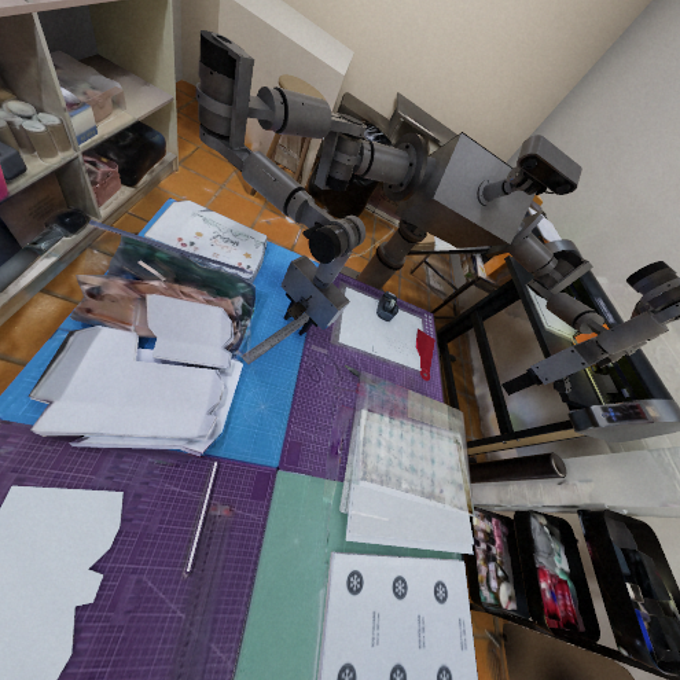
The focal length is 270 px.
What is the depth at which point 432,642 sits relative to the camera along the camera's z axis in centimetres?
49.3

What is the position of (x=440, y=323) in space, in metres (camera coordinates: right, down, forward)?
(0.881, -0.154, 2.351)

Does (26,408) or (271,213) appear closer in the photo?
(26,408)

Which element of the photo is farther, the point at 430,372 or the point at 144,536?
the point at 430,372

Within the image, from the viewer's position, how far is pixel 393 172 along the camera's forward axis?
2.326ft

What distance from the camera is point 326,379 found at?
66.8 centimetres

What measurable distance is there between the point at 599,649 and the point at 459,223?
151.3 cm

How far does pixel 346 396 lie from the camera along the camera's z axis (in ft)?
2.204

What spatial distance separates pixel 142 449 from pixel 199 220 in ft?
1.834

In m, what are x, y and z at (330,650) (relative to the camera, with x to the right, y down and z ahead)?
(-0.015, 0.491, 0.431)

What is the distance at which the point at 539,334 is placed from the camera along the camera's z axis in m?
1.045

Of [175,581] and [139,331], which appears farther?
[139,331]

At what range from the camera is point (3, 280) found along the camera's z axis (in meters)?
0.997

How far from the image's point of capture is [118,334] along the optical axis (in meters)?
0.483

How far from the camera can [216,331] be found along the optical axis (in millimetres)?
544

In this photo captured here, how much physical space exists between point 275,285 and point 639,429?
1.247m

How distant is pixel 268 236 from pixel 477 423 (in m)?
2.047

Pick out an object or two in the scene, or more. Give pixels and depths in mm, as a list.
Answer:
- stained translucent mat [416,436]: 655 mm
- white sheet [364,326]: 810 mm
